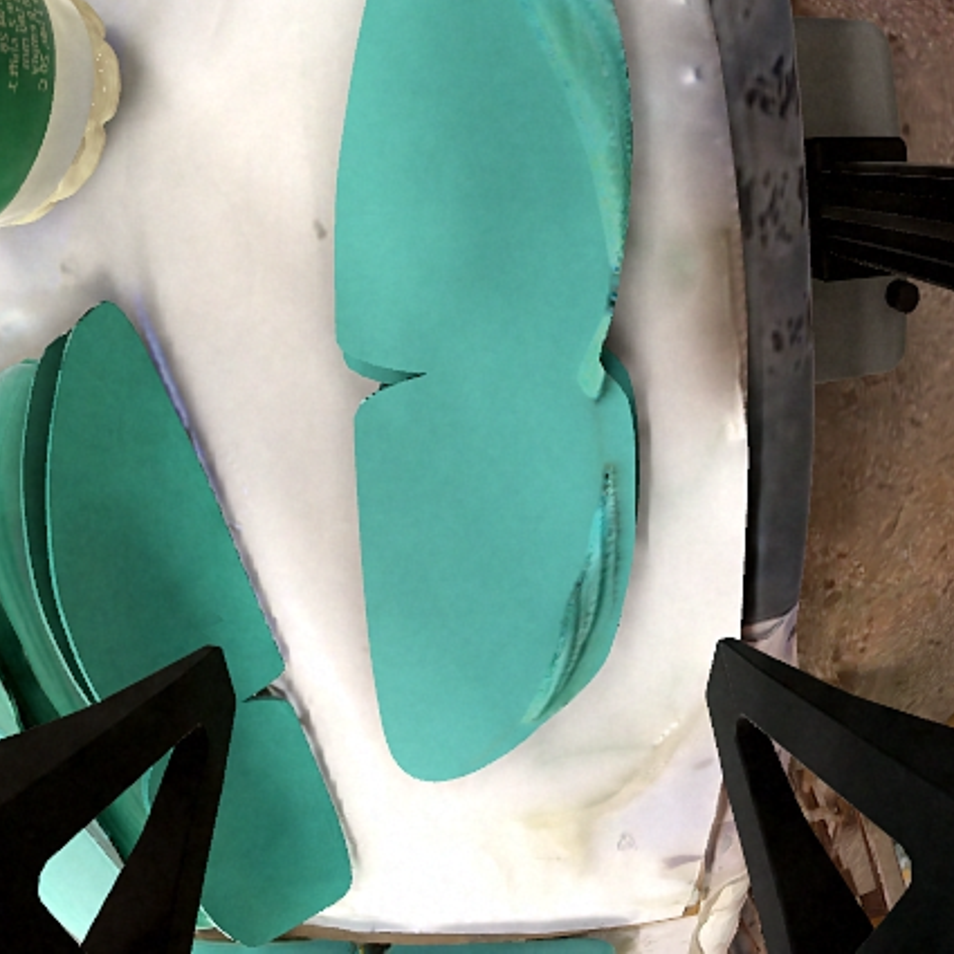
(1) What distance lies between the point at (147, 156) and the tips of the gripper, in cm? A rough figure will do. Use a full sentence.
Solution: Measured at the fingertips, my distance to the point at (147, 156) is 14 cm.
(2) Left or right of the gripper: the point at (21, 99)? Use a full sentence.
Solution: To grasp the point at (21, 99), the jaws have to slide left.
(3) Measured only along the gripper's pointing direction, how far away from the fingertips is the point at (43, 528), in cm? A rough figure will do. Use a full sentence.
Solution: The forward offset of the point at (43, 528) from the gripper's fingertips along the gripper's pointing direction is 4 cm.
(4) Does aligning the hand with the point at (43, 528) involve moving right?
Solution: no
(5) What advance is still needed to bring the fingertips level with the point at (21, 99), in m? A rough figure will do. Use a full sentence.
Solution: Looking down the gripper's axis, the fingertips are behind the point at (21, 99) by 0.02 m.
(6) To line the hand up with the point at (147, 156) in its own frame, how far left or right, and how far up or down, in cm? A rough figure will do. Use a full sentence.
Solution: The alignment correction needed for the point at (147, 156) in the end effector's frame is 8 cm left and 9 cm up.
